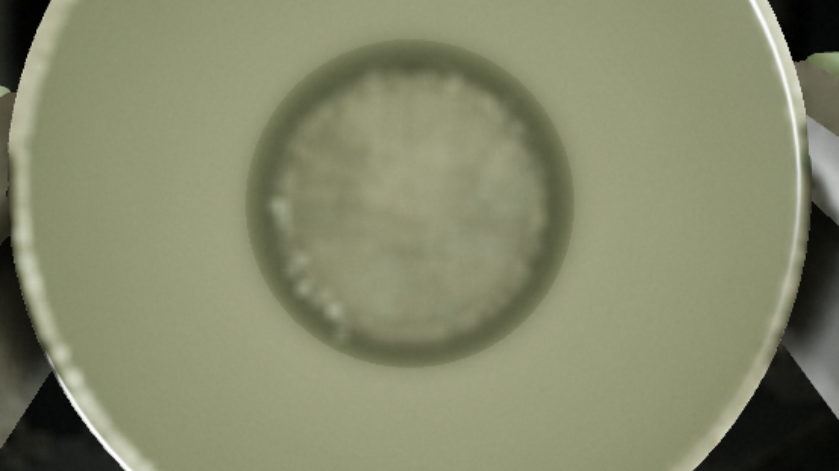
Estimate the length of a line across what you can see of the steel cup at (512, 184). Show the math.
Real span ≈ 6.9 cm
Edges: (9, 184), (811, 184)
Apparent span = 811 - 9 = 802 px
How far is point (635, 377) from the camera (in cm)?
9.0
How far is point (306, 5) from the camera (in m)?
0.114
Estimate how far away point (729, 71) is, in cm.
8.1
